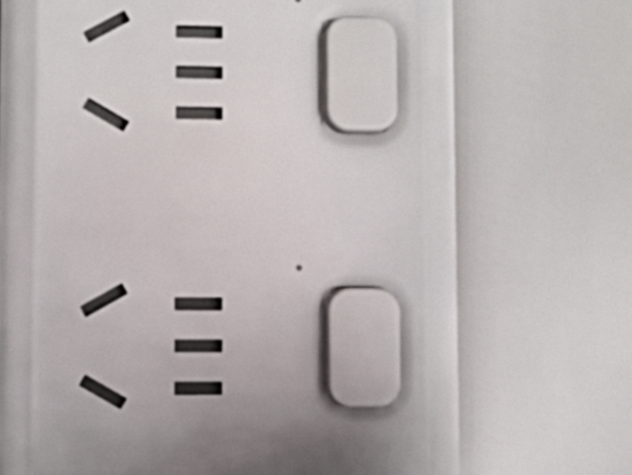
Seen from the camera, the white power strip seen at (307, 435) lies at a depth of 0.145 m.
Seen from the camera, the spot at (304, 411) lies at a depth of 0.145 m.
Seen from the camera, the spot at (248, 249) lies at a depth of 0.146 m.
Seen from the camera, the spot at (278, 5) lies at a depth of 0.149 m.
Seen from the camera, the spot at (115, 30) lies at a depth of 0.144 m.
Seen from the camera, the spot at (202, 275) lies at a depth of 0.144 m.
